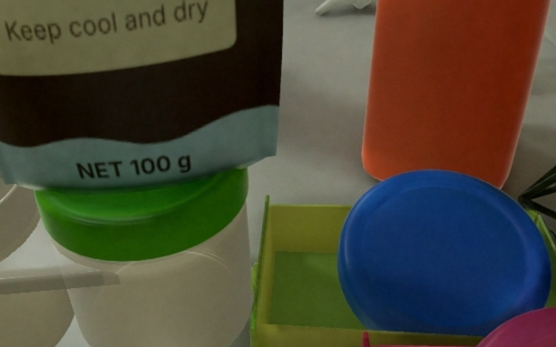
How far from the camera would you say the green lid at [120, 236] is?
=> 186mm.
Measure point [370, 5] to the green lid at [120, 236], straight line.
=> 462mm.
If you stretched a string from point [48, 107] straight to point [434, 1], how long would it be?
=> 183mm.
What depth does the camera see point [434, 1] at?
=> 275mm.
